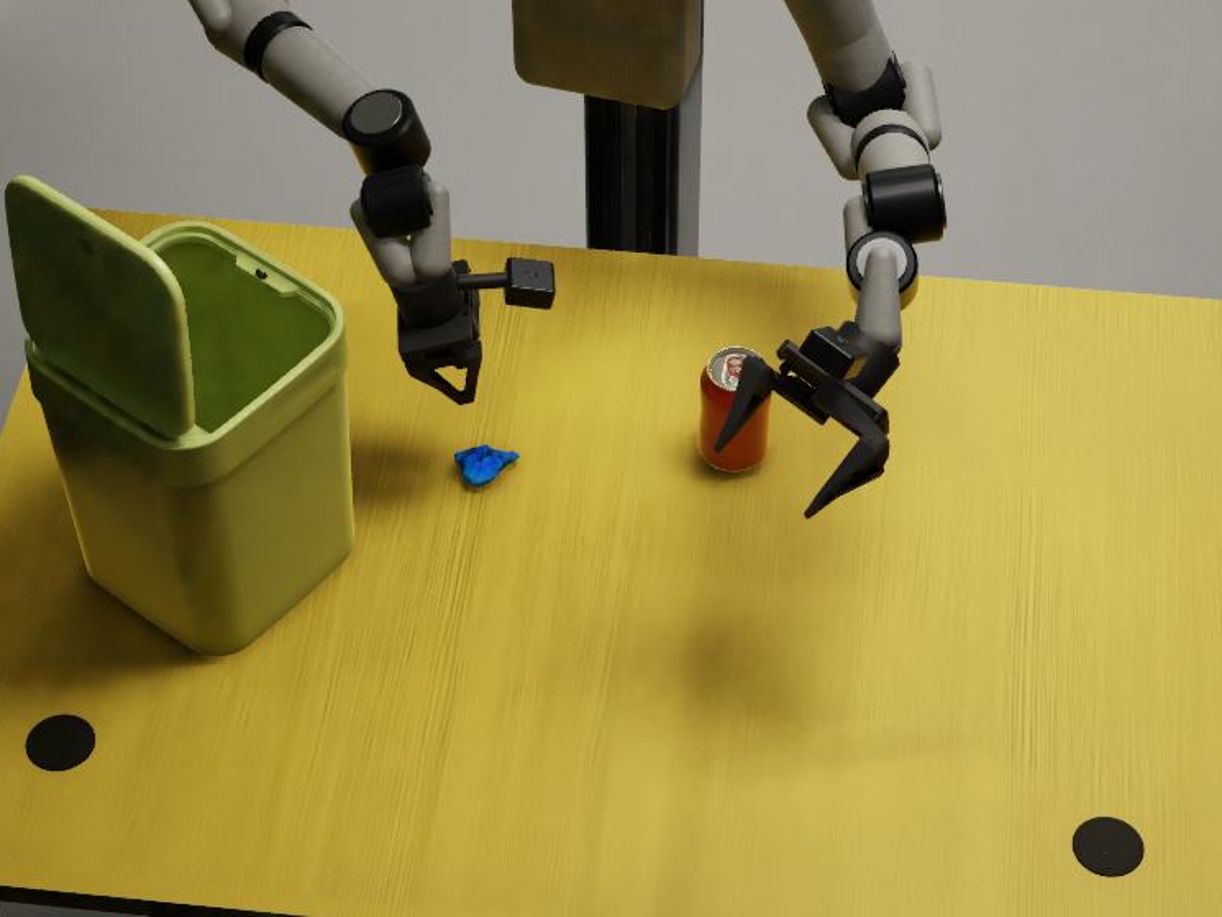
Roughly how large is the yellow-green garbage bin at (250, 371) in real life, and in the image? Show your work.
Physical size: about 37.6 cm
Edge pixels: (169, 224), (230, 654)
Size in pixels = sqrt((230 - 169)^2 + (654 - 224)^2) = 434 px
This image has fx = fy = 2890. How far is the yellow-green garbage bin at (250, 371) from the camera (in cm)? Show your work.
Distance from the camera = focal length * physical size / size in pixels = 2890 * 37.6 / 434 = 250.4 cm
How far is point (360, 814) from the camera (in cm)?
241.0
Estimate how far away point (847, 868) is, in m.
2.37
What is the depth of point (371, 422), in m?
2.71
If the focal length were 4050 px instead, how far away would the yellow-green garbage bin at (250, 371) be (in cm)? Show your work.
Distance from the camera = focal length * physical size / size in pixels = 4050 * 37.6 / 434 = 350.9 cm
